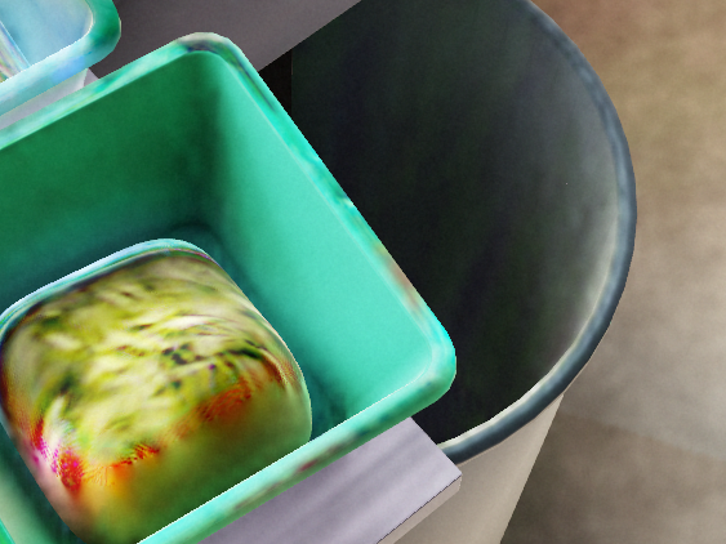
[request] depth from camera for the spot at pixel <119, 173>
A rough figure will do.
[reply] 42 inches
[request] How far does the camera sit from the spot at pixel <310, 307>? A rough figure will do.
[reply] 41 inches
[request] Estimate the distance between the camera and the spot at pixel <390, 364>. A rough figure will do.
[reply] 40 inches
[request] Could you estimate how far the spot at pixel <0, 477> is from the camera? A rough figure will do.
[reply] 39 inches
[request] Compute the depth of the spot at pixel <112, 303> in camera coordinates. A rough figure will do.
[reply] 41 inches
